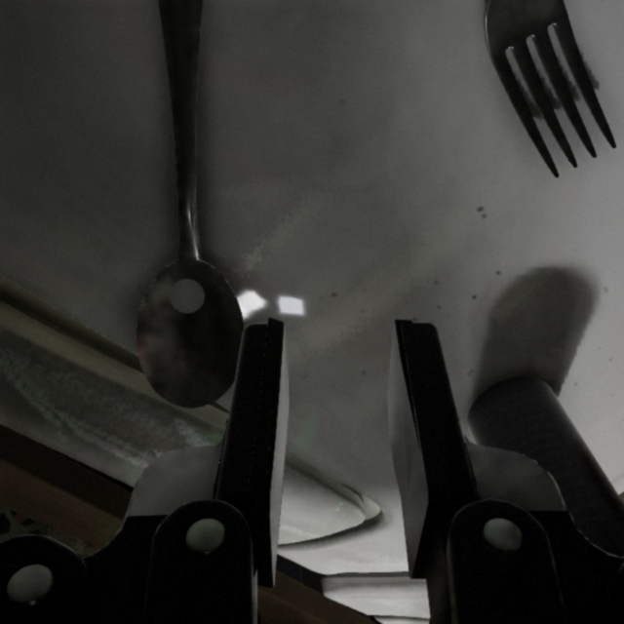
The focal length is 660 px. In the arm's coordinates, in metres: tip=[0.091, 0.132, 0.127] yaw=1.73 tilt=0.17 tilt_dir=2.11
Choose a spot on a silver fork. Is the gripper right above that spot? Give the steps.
Silver fork: pixel (522, 19)
Going straight down, the gripper lands at: (272, 152)
Gap right in the picture: about 0.078 m
Gap up in the picture: about 0.037 m
Picture right, in the arm's axes = (cos(yaw), sin(yaw)) = (cos(1.73), sin(1.73)) = (-0.159, 0.987)
Picture up, in the arm's axes = (-sin(yaw), cos(yaw)) = (-0.987, -0.159)
Move = gap right * picture right + gap up * picture up = 0.078 * (-0.159, 0.987) + 0.037 * (-0.987, -0.159) = (-0.049, 0.071) m
Target = tip + move = (0.091, 0.132) + (-0.049, 0.071) = (0.042, 0.203) m
Length of the move = sqrt((-0.049)^2 + 0.071^2) = 0.086 m
Lined up (within 0.02 m)? 0.086 >= 0.02, so no
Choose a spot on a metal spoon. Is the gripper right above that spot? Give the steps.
Metal spoon: pixel (173, 338)
Going straight down, the gripper lands at: (272, 152)
Gap right in the picture: about -0.039 m
Gap up in the picture: about -0.067 m
Picture right, in the arm's axes = (cos(yaw), sin(yaw)) = (cos(1.73), sin(1.73)) = (-0.159, 0.987)
Picture up, in the arm's axes = (-sin(yaw), cos(yaw)) = (-0.987, -0.159)
Move = gap right * picture right + gap up * picture up = -0.039 * (-0.159, 0.987) + (-0.067) * (-0.987, -0.159) = (0.072, -0.028) m
Target = tip + move = (0.091, 0.132) + (0.072, -0.028) = (0.163, 0.104) m
Length of the move = sqrt(0.072^2 + (-0.028)^2) = 0.077 m
Lined up (within 0.02 m)? 0.077 >= 0.02, so no
